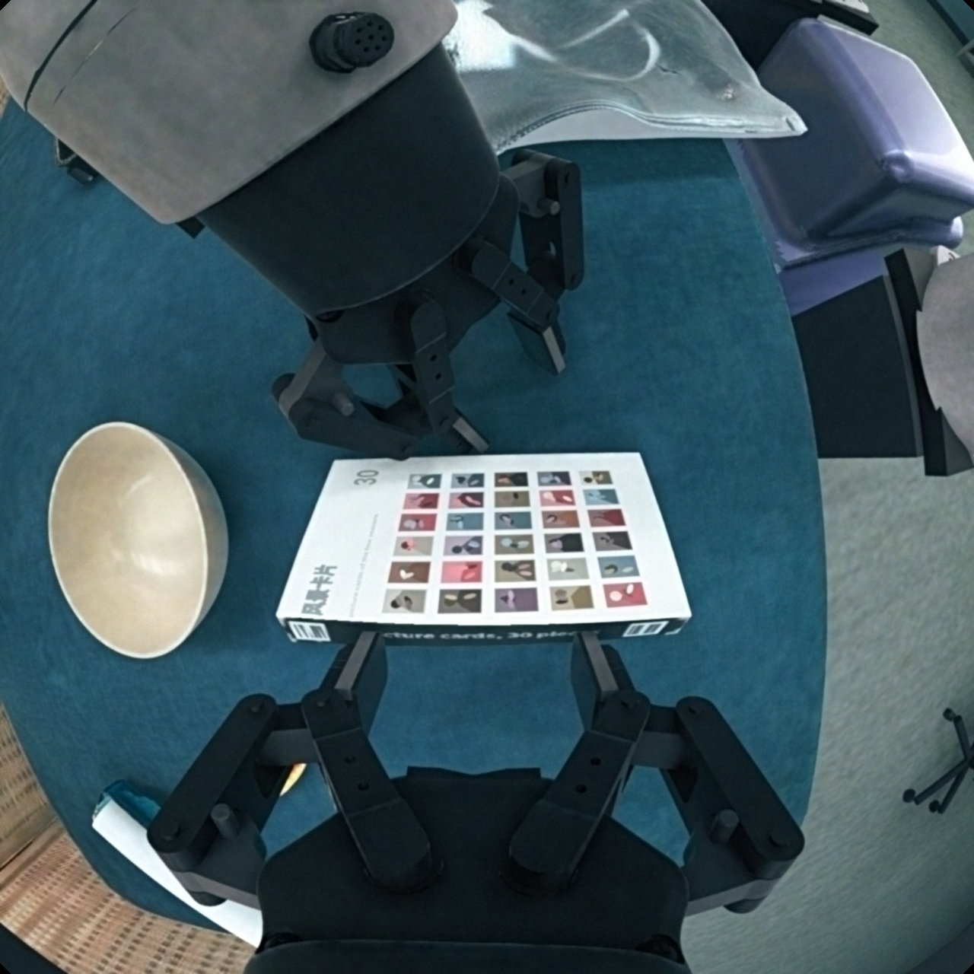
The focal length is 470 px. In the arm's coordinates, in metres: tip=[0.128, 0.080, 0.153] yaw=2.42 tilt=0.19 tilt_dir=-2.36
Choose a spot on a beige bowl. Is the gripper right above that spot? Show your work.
Beige bowl: at (123, 522)
Where the gripper would land: (479, 595)
Error right in the image ≈ -0.216 m
Error up in the image ≈ 0.036 m
Image right, in the arm's axes = (cos(yaw), sin(yaw)) = (cos(2.42), sin(2.42)) = (-0.751, 0.661)
Image up, in the arm's axes = (-sin(yaw), cos(yaw)) = (-0.661, -0.751)
Move = error right × image right + error up × image up = -0.216 × (-0.751, 0.661) + 0.036 × (-0.661, -0.751) = (0.138, -0.170) m
New position = tip + move = (0.128, 0.080) + (0.138, -0.170) = (0.266, -0.090) m
Distance to move = √(0.138² + (-0.170)²) = 0.219 m
Lined up (within 0.02 m)? 0.219 ≥ 0.02, so no
